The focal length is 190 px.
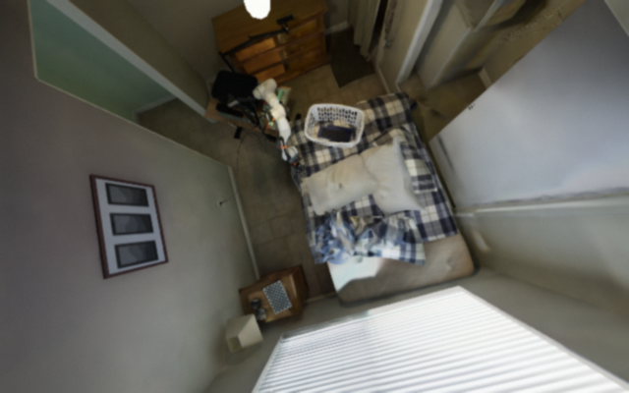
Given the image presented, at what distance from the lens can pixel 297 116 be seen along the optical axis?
294.9 centimetres

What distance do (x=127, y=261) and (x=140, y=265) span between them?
86 millimetres

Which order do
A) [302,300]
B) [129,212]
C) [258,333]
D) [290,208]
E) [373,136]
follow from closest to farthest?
1. [129,212]
2. [258,333]
3. [373,136]
4. [302,300]
5. [290,208]

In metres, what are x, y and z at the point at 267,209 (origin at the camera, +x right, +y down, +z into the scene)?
(-0.708, 0.201, 2.949)

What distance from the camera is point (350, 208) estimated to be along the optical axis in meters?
2.099

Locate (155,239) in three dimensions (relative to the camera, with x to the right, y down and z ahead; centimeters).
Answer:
(-122.8, 33.1, 150.3)

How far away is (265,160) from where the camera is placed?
119.87 inches

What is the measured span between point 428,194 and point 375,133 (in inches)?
33.28

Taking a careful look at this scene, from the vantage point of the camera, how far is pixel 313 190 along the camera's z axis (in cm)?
213.3

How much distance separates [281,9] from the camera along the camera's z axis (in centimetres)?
230.6

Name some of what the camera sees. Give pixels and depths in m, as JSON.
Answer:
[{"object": "lamp", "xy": [243, 325], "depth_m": 1.761}, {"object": "white dotted board", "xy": [273, 293], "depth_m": 2.129}, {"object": "blue crumpled cloth", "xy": [340, 242], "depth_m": 2.041}, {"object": "white basket", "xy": [338, 106], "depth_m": 2.014}, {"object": "cream pillow", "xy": [339, 190], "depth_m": 2.033}]

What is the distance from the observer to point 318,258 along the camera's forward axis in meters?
2.068

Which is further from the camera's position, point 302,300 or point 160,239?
point 302,300

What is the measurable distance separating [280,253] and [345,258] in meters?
1.180

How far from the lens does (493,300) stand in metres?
1.467

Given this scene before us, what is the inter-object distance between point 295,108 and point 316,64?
0.739 m

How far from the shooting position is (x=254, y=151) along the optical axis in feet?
10.139

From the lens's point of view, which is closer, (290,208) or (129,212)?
(129,212)
